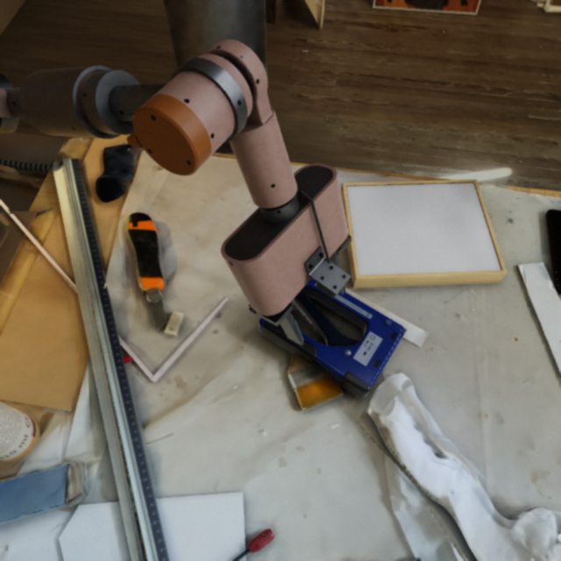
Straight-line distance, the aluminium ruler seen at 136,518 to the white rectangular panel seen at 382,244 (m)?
approximately 0.475 m
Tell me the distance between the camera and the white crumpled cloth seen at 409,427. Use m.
approximately 0.563 m
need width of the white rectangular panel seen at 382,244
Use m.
approximately 0.205 m
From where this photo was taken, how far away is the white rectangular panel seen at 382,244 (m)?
approximately 0.682 m
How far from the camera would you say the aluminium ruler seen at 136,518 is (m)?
approximately 0.517 m
